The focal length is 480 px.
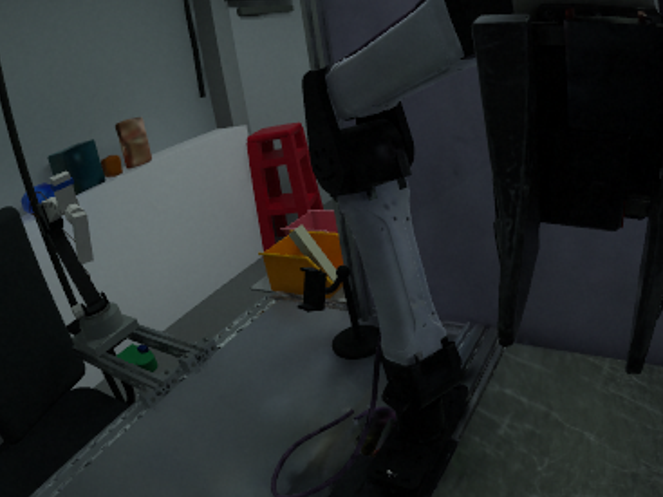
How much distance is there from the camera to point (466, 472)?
0.546m

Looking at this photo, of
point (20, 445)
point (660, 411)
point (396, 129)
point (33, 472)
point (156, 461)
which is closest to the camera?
point (396, 129)

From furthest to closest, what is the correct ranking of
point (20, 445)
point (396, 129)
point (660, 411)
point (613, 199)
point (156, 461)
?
1. point (20, 445)
2. point (156, 461)
3. point (660, 411)
4. point (396, 129)
5. point (613, 199)

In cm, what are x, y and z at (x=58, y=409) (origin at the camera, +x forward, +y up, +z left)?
(127.8, -46.5, 86.2)

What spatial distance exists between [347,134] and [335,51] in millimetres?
373

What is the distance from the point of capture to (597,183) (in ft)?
0.609

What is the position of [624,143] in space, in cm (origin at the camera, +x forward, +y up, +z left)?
(16.8, 4.6, -11.7)

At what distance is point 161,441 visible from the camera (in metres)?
0.713

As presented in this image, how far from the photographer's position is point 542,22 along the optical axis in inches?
6.44

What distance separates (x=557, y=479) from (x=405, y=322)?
0.286 metres

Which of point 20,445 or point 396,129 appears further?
point 20,445

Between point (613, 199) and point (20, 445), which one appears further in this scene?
point (20, 445)

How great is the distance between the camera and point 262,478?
0.605m

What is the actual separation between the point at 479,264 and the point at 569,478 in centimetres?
39.5

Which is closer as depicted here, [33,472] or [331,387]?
[331,387]

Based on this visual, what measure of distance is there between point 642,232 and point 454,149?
12.48 inches

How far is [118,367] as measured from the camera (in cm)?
89.0

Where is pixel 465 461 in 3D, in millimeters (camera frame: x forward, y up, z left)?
(563, -276, -170)

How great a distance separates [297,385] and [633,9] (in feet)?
2.421

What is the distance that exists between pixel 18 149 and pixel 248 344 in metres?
0.748

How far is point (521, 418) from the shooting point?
0.610m

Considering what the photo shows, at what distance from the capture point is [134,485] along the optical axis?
2.065 ft

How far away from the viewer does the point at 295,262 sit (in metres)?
1.062
